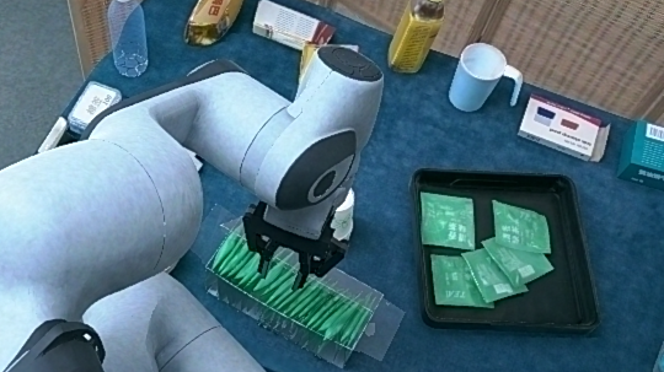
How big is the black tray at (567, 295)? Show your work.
True span ≈ 28.3 cm
Opposite edges: (414, 247), (588, 255)
Span in pixels = √((588 − 414)² + (255 − 247)²) = 174 px
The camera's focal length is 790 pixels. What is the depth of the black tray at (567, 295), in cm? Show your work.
Depth = focal length × true span ÷ span in pixels = 790 × 28.3 ÷ 174 = 128.5 cm
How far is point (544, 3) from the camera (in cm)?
194.2
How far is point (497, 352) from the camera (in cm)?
120.0
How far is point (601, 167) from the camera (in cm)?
137.3
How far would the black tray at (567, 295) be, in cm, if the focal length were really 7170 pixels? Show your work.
Depth = focal length × true span ÷ span in pixels = 7170 × 28.3 ÷ 174 = 1166.2 cm
